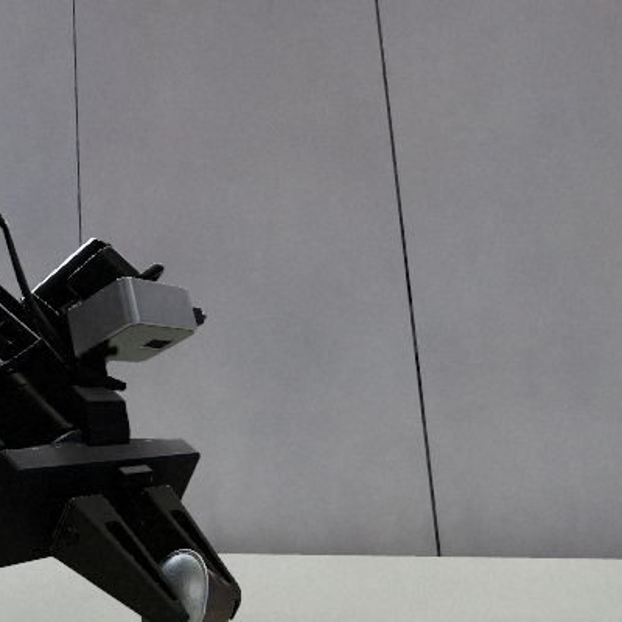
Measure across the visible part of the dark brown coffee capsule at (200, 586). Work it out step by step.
Real size ≈ 1.9 cm
Edges: (178, 598), (219, 577)
Size in pixels = sqrt((219 - 178)^2 + (598 - 577)^2) = 46 px
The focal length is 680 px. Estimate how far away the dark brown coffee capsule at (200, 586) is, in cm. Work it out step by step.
Distance from the camera = focal length * real size / size in pixels = 680 * 1.9 / 46 = 28.1 cm
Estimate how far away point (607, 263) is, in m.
0.49
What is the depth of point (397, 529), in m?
0.56
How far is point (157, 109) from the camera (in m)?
0.74
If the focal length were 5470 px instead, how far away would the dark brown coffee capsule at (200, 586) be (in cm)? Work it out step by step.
Distance from the camera = focal length * real size / size in pixels = 5470 * 1.9 / 46 = 225.9 cm
